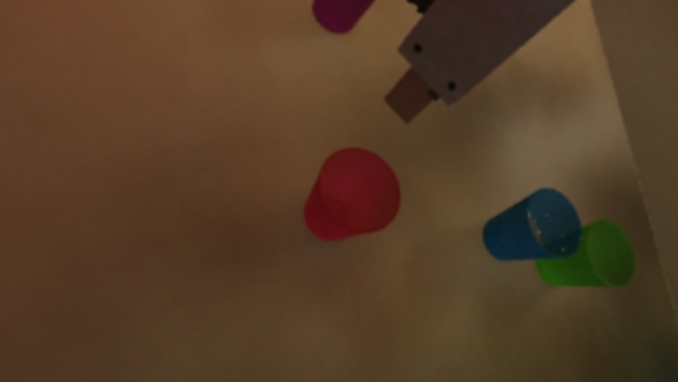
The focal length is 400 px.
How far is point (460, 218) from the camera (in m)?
0.470
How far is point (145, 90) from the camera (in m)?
0.368
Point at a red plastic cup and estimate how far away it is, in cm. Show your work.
Position in the image: (360, 184)
Opposite edges: (310, 194), (399, 194)
Span in the image = 399 - 310 = 89 px
Actual span ~ 7.8 cm
Distance from the camera = focal length * actual span / span in the image = 400 * 7.8 / 89 = 35.1 cm
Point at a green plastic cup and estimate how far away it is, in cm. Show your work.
Position in the image: (597, 256)
Opposite edges: (585, 226), (585, 285)
Span in the image = 285 - 226 = 59 px
Actual span ~ 6.6 cm
Distance from the camera = focal length * actual span / span in the image = 400 * 6.6 / 59 = 44.7 cm
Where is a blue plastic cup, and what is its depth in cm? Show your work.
Position in the image: (547, 212)
Opposite edges: (530, 195), (533, 260)
Span in the image = sqrt((533 - 530)**2 + (260 - 195)**2) = 65 px
Actual span ~ 6.9 cm
Distance from the camera = focal length * actual span / span in the image = 400 * 6.9 / 65 = 42.5 cm
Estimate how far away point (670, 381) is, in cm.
53.4
